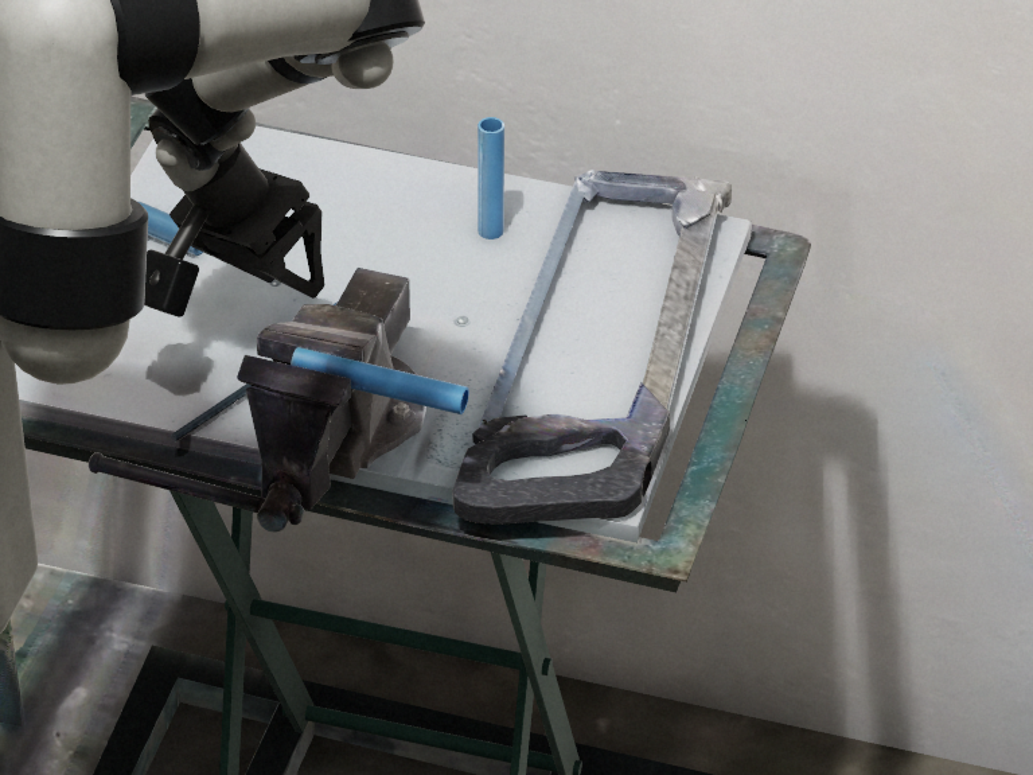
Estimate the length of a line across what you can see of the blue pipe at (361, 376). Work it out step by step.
Actual size ≈ 13.3 cm
Edges: (292, 360), (467, 401)
Size in the image = √((467 − 292)² + (401 − 360)²) = 180 px
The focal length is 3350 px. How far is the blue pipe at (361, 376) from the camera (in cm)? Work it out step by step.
Depth = focal length × actual size ÷ size in the image = 3350 × 13.3 ÷ 180 = 247.5 cm
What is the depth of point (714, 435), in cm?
263.0
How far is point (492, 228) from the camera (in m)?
2.76
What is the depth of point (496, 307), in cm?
270.6
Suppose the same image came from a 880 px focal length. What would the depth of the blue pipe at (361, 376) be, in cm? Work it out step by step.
Depth = focal length × actual size ÷ size in the image = 880 × 13.3 ÷ 180 = 65.0 cm
